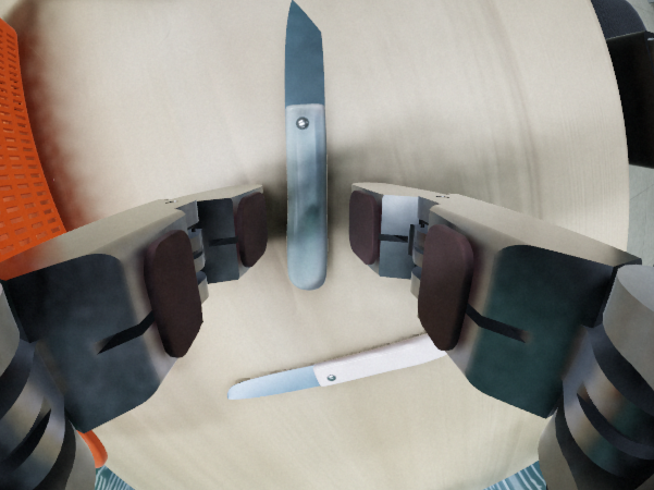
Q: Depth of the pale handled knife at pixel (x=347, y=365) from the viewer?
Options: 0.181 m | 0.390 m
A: 0.181 m
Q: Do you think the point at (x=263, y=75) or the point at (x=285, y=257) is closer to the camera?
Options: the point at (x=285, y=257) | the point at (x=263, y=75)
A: the point at (x=263, y=75)
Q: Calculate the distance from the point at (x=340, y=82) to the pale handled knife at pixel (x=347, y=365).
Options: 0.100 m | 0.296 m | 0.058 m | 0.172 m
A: 0.172 m
